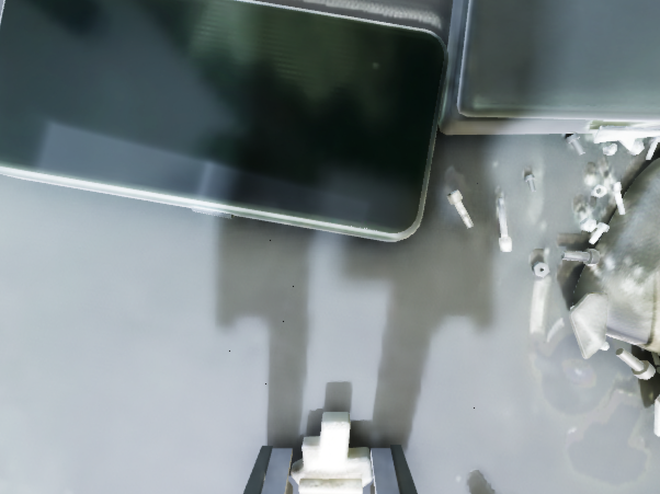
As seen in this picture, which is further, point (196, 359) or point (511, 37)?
point (196, 359)

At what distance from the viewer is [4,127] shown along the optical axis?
0.422 ft

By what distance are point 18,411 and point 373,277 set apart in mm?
154

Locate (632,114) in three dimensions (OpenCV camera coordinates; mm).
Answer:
(101, -44, 114)

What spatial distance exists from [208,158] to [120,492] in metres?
0.138

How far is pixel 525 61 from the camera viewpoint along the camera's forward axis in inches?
4.48

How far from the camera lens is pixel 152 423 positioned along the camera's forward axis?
14.4 centimetres

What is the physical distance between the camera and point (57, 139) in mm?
128

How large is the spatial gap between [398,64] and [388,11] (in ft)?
0.121

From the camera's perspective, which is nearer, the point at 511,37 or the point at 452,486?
the point at 511,37

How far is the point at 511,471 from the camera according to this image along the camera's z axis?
0.140 metres

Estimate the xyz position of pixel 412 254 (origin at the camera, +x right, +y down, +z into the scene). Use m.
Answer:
(0.034, 0.003, 0.142)

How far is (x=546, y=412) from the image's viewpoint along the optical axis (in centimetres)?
14.0

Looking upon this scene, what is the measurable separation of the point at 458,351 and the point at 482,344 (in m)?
0.010

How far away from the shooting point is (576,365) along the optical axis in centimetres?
14.0

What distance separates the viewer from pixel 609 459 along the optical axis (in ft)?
0.457
